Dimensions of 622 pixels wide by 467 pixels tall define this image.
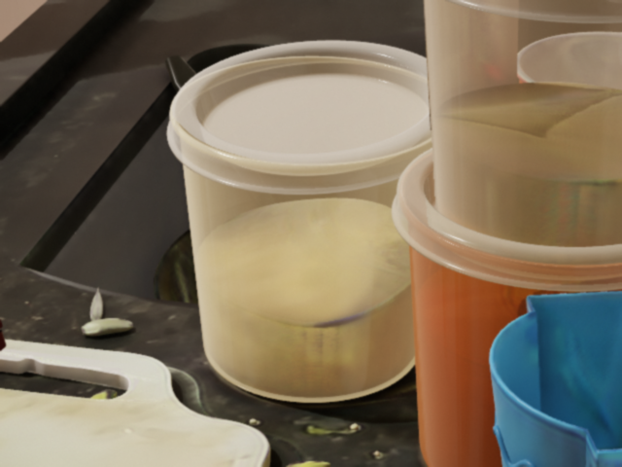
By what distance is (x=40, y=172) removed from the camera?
104.6cm

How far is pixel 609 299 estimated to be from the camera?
0.672 m

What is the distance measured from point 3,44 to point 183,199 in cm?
15.9

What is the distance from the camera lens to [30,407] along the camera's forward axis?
800 mm

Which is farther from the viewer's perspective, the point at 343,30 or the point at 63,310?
the point at 343,30

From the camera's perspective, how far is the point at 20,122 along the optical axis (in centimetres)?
111.4

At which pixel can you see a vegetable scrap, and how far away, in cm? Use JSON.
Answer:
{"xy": [111, 327], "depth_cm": 87.3}

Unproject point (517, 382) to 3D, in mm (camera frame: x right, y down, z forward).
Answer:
(76, 55, 657)

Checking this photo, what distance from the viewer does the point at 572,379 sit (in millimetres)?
683

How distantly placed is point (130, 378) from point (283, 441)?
82 mm

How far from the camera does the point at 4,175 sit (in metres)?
1.043

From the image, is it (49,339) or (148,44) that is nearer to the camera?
(49,339)

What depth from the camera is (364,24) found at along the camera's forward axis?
1.275 m

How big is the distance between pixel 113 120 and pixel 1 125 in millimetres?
72

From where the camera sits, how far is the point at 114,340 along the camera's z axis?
2.858 ft

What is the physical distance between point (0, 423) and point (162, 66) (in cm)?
45.8

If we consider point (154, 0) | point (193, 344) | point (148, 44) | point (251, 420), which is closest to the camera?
point (251, 420)

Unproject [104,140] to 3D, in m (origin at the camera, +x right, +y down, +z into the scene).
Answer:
(-0.127, -0.057, 1.089)
